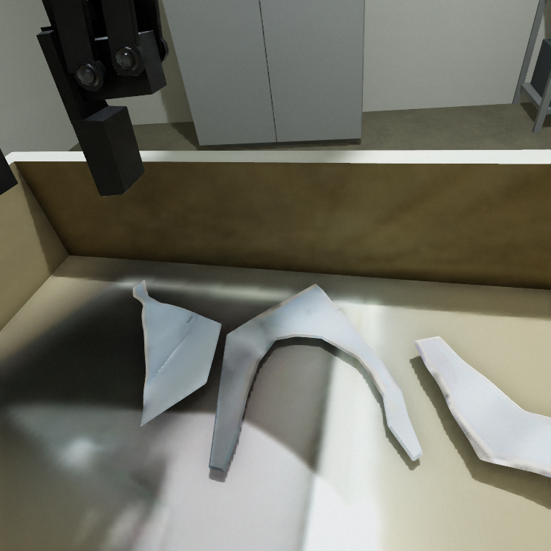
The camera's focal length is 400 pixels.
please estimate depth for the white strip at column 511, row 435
5.5 inches
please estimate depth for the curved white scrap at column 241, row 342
7.6 inches
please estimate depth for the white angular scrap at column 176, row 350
7.6 inches
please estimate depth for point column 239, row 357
7.3 inches
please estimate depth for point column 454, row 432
6.1 inches
